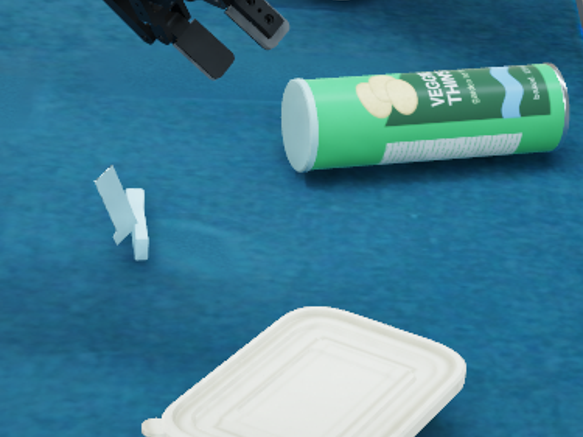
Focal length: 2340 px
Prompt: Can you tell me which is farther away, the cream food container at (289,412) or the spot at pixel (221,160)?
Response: the spot at pixel (221,160)

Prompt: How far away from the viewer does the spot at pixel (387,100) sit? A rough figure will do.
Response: approximately 1.7 meters

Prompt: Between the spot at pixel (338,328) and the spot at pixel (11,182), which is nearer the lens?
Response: the spot at pixel (338,328)

